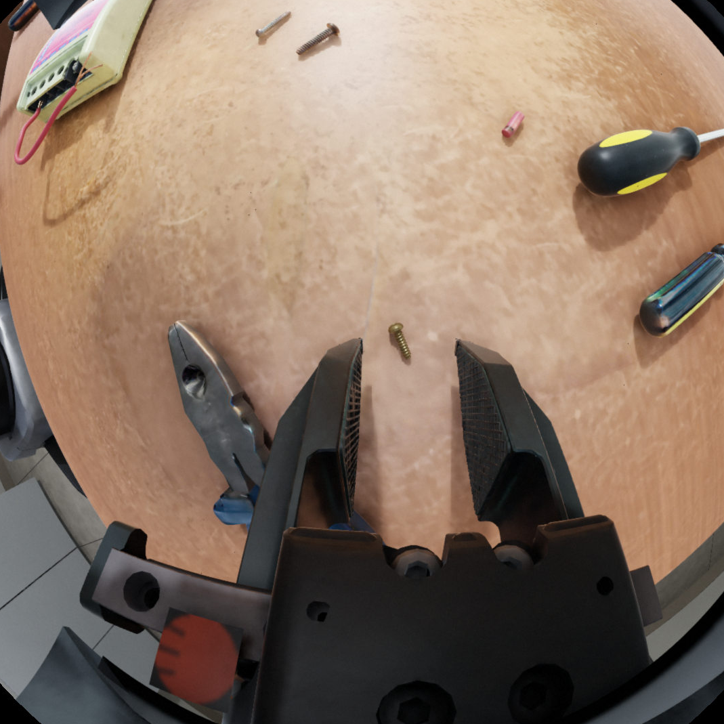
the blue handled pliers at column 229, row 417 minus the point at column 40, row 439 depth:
-78 millimeters.
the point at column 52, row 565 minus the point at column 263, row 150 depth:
757 millimeters.
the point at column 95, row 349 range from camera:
133 millimeters.
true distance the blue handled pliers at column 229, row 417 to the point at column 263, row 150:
105 millimeters.
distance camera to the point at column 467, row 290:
117 millimeters.
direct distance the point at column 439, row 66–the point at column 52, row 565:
1936 millimeters.
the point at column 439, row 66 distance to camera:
103 millimeters.
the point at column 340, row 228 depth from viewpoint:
117 millimeters.
